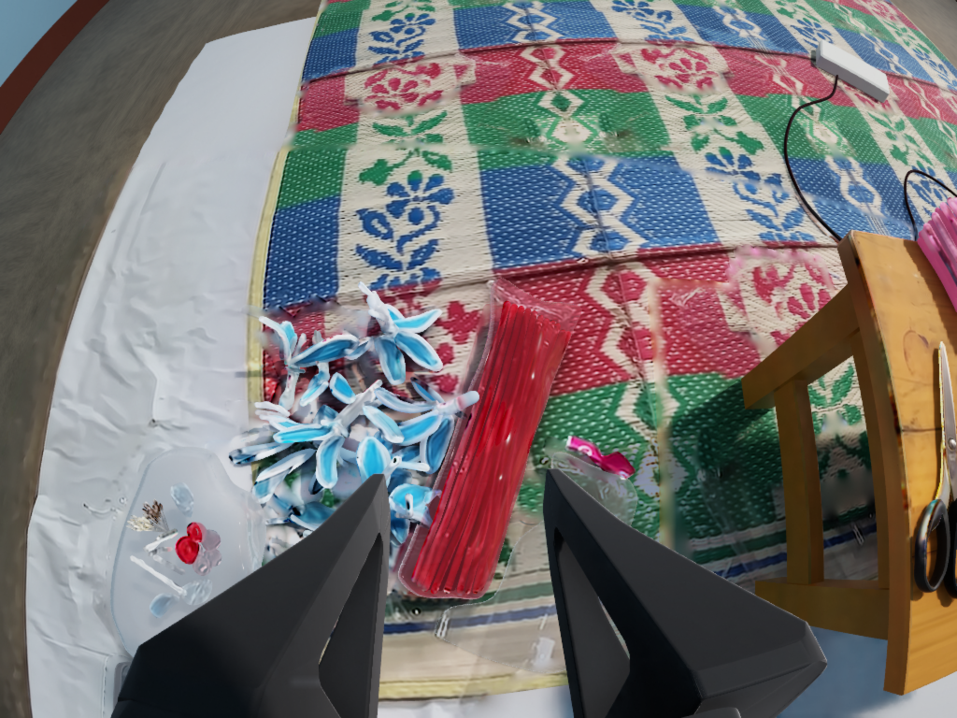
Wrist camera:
**Question:** I need the offset from my fingertips to the surface at (924, 242) along my own left/right, up/down and forward/back axes. Reply in plain English.
**Answer:** To touch the surface at (924, 242), the robot must shift its gripper 34.0 cm right, 4.8 cm up and 15.3 cm forward.

**Question:** Aligning with the surface at (956, 204). Lateral correction? Vertical correction? Reply in plain English.
**Answer:** Pointing the fingers straight at the surface at (956, 204) calls for a shift of 34.9 cm right and 8.3 cm up.

**Question:** Which direction, left or right, aligns the end effector with the blue flower at pixel (331, 440)? Reply in plain English.
**Answer:** The blue flower at pixel (331, 440) lies to the gripper's left.

**Question:** The blue flower at pixel (331, 440) — how far ahead of the fingertips along the approach axis? Reply in plain English.
**Answer:** The approach-axis offset between the TCP and the blue flower at pixel (331, 440) is 29.5 cm.

**Question:** From the jaws, how far left or right is the surface at (447, 480)? Reply in plain English.
**Answer:** The off-center distance of the surface at (447, 480) from the gripper centerline is 1.5 cm left.

**Question:** How far does the hand need to go straight ahead to be even with the surface at (956, 204)? Reply in plain English.
**Answer:** The gripper's remaining advance to be level with the surface at (956, 204) is 13.5 cm.

**Question:** The surface at (447, 480): how far in front of the fingers, along the direction the hand points? Reply in plain English.
**Answer:** Only counting the approach direction, the surface at (447, 480) is forward of the fingertip plane by 25.6 cm.

